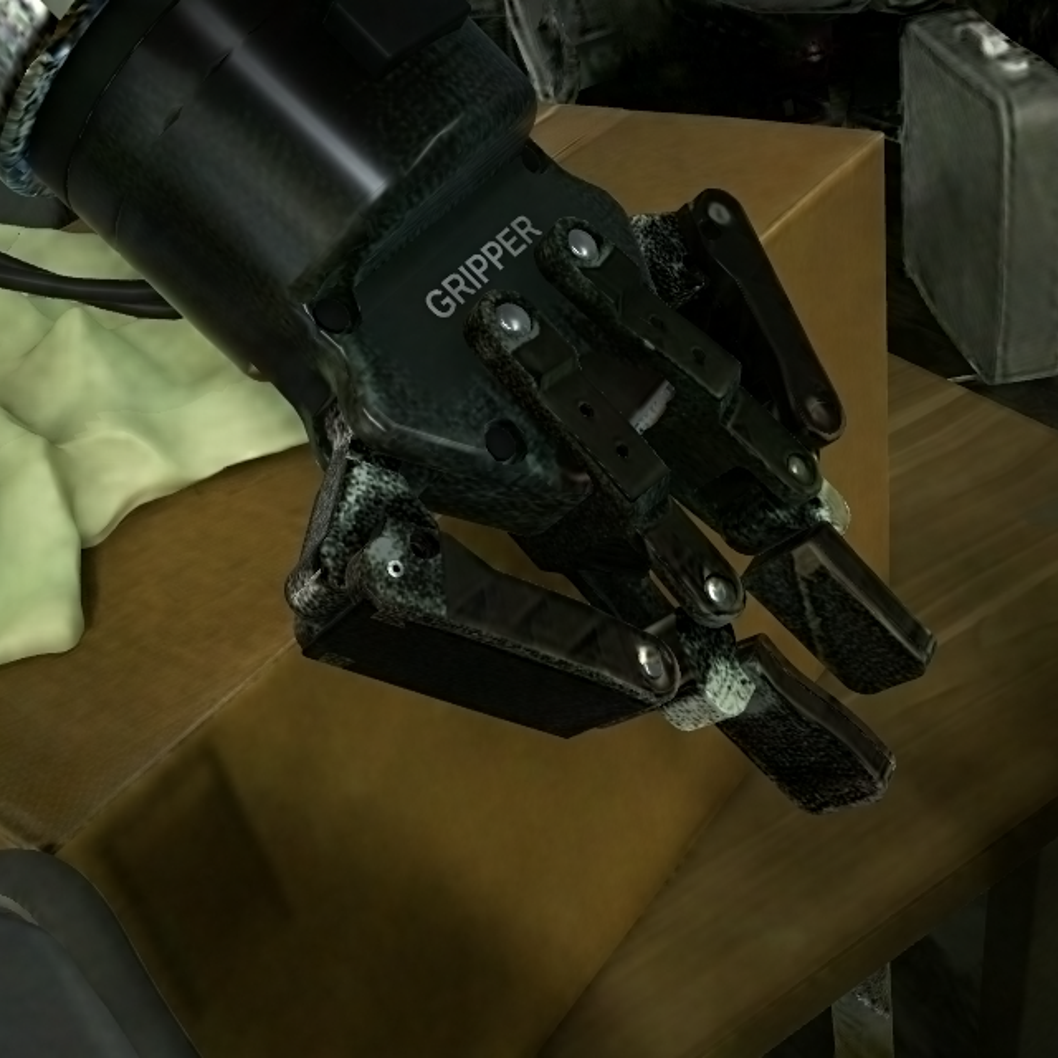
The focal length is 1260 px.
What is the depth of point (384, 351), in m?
0.206
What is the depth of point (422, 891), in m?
0.420
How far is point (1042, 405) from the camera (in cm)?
209.6
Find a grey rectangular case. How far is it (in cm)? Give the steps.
Pixel: (979, 154)
Edge pixels: (981, 385), (986, 20)
Span in the image = sqrt((986 - 981)**2 + (385 - 20)**2) = 365 px
Physical span ~ 61.2 cm
Distance = focal length * physical span / span in the image = 1260 * 61.2 / 365 = 211.3 cm
